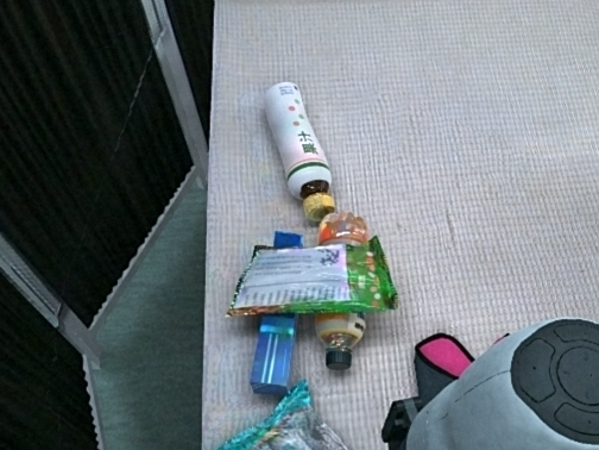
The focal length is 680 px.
Of the white bottle @ (308, 182) and the blue box @ (264, 377), the lower depth value goes to the blue box.
To fit around the white bottle @ (308, 182), the fingers should spread 0.055 m.
At its longest, the green snack bag @ (350, 264) measures roughly 0.188 m.
